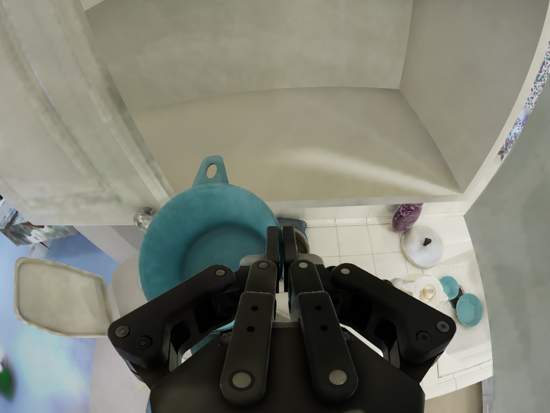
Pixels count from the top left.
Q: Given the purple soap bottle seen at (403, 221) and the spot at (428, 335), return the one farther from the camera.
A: purple soap bottle seen at (403, 221)
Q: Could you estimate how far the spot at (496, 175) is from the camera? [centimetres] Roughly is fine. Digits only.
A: 20
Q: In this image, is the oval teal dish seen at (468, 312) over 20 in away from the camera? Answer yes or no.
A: yes
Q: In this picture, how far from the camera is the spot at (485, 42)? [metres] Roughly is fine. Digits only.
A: 0.16
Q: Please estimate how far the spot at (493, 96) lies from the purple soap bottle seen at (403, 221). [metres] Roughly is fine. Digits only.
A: 0.59
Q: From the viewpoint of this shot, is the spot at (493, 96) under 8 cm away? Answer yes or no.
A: no
